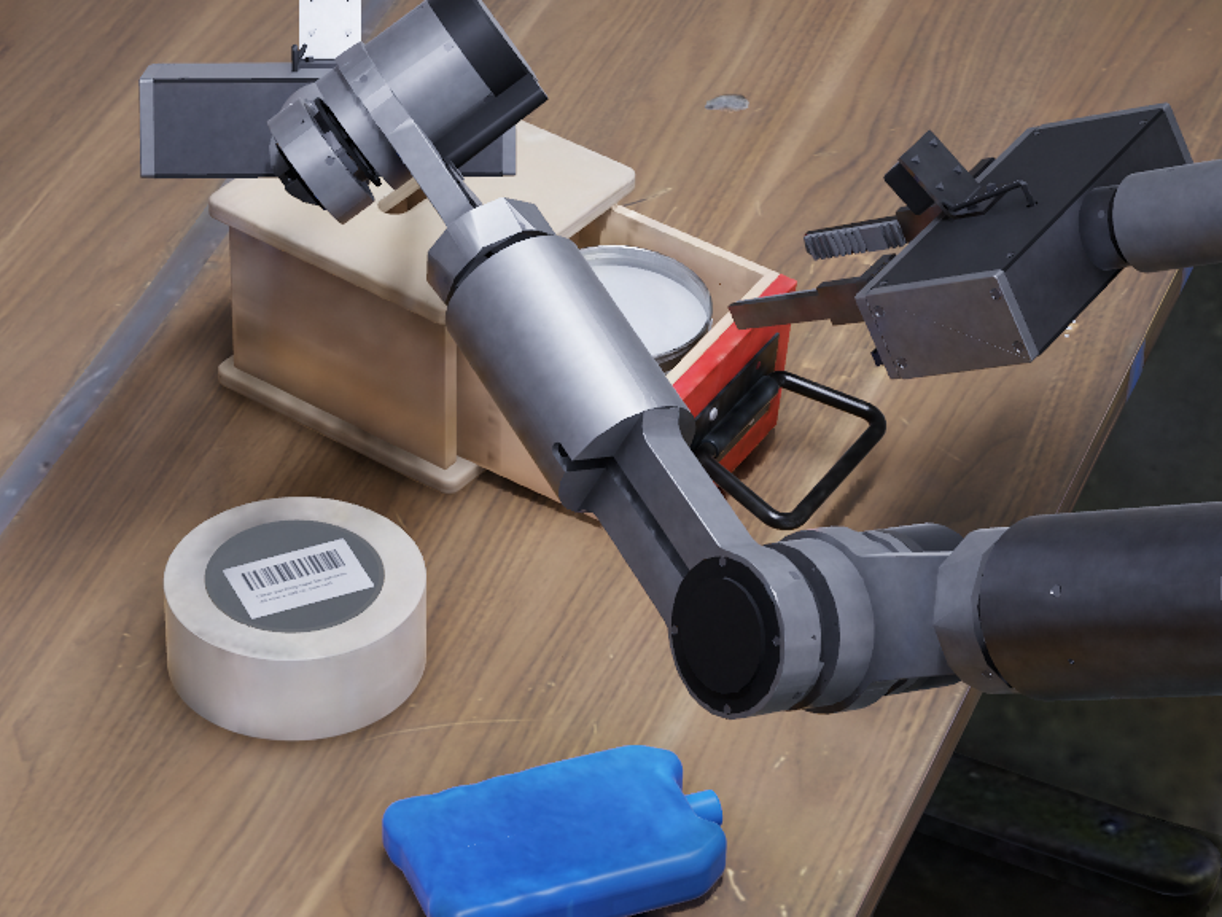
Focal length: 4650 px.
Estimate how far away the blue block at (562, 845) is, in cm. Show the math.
Physical size ≈ 14.3 cm
Opposite edges: (409, 883), (720, 807)
Size in pixels = sqrt((720 - 409)^2 + (883 - 807)^2) = 320 px
Distance from the camera = focal length * physical size / size in pixels = 4650 * 14.3 / 320 = 207.8 cm
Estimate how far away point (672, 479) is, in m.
1.719
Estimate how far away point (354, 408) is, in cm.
224.8
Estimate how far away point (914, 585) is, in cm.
169.1
